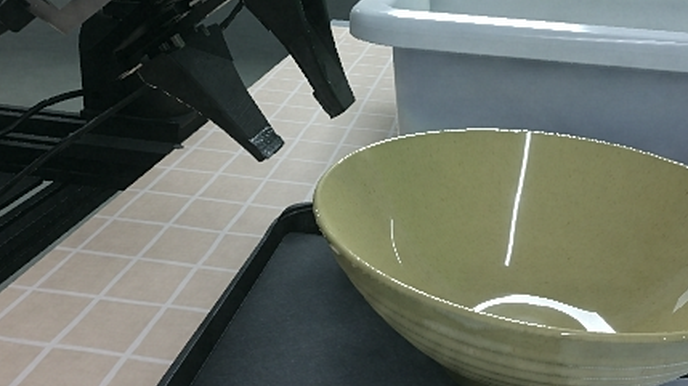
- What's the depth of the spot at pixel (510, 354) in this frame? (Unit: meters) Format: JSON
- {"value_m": 0.28}
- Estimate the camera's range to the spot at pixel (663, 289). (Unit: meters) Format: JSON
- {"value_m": 0.39}
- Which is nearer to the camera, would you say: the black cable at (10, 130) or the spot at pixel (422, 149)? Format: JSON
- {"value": "spot at pixel (422, 149)"}
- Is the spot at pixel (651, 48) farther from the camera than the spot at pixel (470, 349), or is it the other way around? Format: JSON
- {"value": "spot at pixel (651, 48)"}
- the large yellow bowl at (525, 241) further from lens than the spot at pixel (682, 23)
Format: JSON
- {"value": false}
